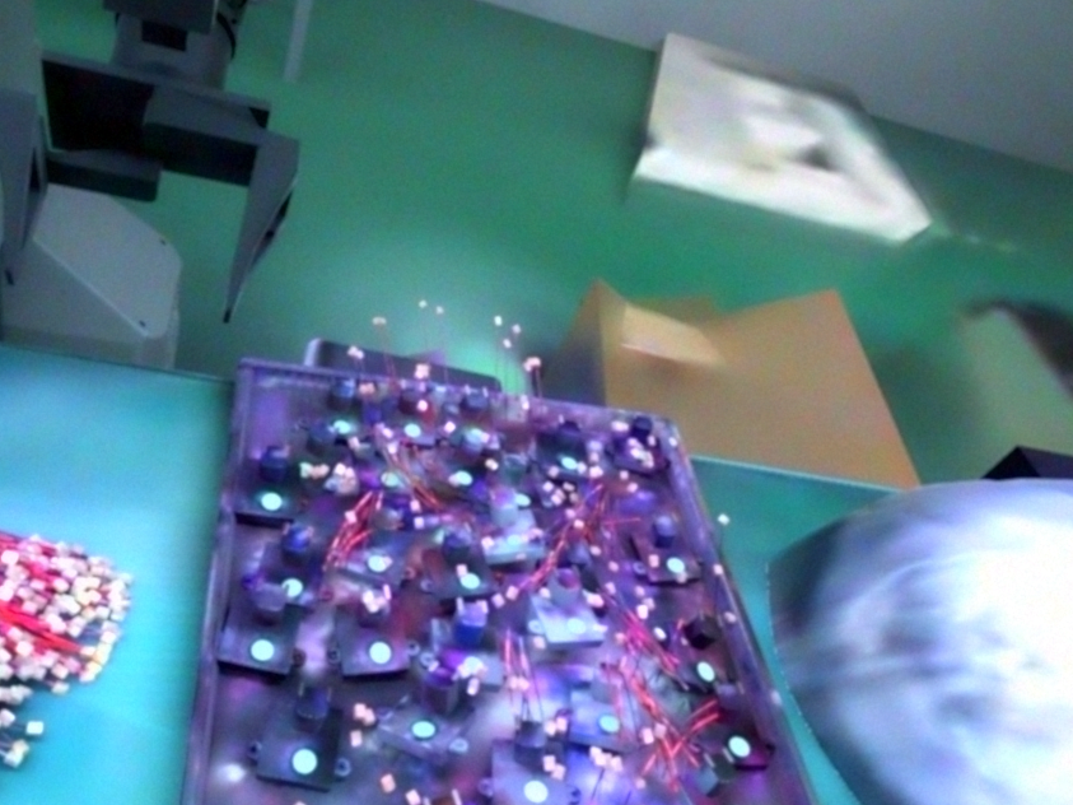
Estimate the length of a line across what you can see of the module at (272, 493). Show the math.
True span ≈ 4.2 cm
Edge pixels: (269, 522), (279, 447)
Span in pixels = √((279 − 269)² + (522 − 447)²) = 76 px
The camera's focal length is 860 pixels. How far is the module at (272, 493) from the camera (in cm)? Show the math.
Distance from the camera = focal length × true span / span in pixels = 860 × 4.2 / 76 = 47.5 cm
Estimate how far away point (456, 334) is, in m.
1.864
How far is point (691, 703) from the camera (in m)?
0.476
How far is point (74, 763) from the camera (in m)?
0.373
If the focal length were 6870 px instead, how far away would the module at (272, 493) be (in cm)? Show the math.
Distance from the camera = focal length × true span / span in pixels = 6870 × 4.2 / 76 = 379.7 cm
